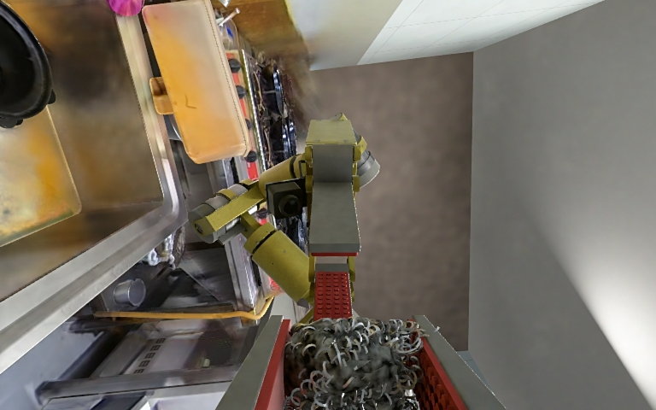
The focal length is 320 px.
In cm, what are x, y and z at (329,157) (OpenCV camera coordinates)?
(0.1, -2.8, 18.6)

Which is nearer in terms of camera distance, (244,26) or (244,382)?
(244,382)

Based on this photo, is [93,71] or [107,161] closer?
[93,71]

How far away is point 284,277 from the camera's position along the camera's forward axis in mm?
606

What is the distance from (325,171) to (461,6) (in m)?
1.64

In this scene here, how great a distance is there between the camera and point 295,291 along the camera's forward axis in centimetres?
60.3

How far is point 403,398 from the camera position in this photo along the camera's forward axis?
0.335ft

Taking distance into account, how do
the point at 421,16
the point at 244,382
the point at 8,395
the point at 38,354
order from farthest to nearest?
the point at 421,16
the point at 38,354
the point at 8,395
the point at 244,382

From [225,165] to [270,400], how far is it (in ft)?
3.50

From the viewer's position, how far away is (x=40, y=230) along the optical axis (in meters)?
0.59

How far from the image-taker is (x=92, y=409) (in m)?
1.08

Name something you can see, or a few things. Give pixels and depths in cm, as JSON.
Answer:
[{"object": "yellow hose", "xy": [218, 315], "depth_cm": 118.8}, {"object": "plastic tub", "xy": [185, 23], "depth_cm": 60.0}, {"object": "grey cylindrical container", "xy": [136, 287], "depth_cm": 141.6}, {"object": "grey steel wool scrubber", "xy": [316, 361], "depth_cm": 9.7}]

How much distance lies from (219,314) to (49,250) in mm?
789

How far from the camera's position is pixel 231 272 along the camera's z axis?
3.885ft

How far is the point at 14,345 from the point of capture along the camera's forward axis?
34.6cm

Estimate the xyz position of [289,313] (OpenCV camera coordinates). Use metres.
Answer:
(-0.236, 0.661, 1.938)

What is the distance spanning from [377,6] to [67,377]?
195.4 cm

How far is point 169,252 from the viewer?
1.27m
